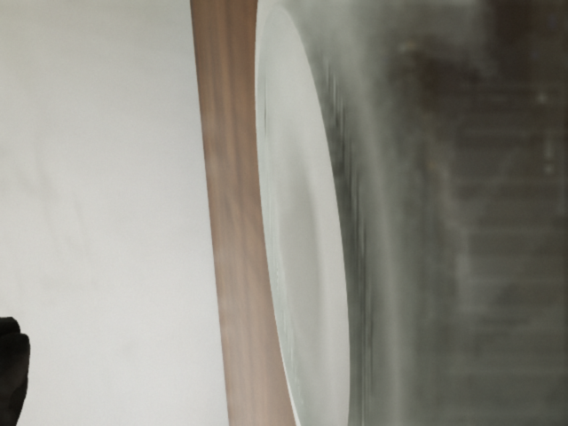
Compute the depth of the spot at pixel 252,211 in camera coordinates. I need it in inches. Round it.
13 inches

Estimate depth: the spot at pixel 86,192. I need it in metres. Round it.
0.41 metres

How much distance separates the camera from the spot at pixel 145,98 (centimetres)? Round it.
39 centimetres

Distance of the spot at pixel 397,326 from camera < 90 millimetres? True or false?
True

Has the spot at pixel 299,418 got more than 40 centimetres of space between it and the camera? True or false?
False

